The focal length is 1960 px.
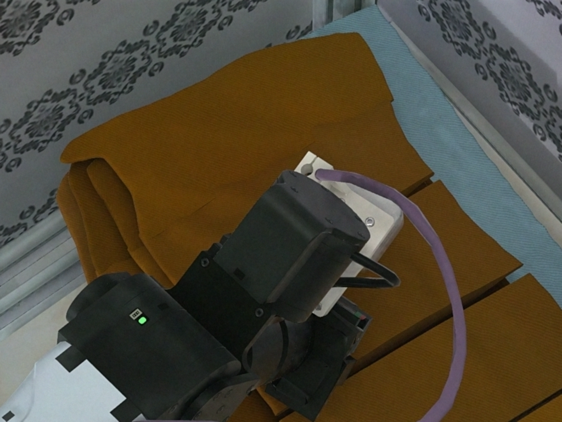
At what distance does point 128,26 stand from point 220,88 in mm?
77

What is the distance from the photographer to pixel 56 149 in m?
1.350

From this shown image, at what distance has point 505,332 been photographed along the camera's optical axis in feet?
3.938

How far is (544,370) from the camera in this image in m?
1.193

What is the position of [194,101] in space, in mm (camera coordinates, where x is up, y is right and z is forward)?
(69, -55, 1253)

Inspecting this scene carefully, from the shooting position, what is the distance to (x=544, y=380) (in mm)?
1192

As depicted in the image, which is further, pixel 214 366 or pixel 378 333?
pixel 378 333

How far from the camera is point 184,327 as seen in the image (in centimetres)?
95.1

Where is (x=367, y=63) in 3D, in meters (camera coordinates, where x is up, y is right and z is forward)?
(0.095, 0.056, 1.272)

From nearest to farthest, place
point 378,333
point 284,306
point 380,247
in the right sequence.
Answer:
point 284,306 → point 380,247 → point 378,333

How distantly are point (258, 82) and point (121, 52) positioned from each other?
0.104 metres

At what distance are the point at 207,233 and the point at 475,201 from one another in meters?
0.202

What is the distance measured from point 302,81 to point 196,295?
0.999ft

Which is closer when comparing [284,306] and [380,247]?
[284,306]

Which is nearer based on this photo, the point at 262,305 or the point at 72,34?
the point at 262,305

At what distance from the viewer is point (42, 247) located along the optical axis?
1.408 m

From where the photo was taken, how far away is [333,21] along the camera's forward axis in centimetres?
135.5

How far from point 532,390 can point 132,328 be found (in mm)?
337

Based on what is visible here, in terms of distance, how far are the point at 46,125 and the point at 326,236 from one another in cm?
37.9

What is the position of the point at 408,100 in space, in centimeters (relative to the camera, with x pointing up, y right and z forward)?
(7.5, 8.7, 133.8)

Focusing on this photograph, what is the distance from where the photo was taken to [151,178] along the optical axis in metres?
1.227

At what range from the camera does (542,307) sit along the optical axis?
1213 mm

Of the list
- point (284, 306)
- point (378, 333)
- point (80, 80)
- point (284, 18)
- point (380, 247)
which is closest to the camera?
point (284, 306)
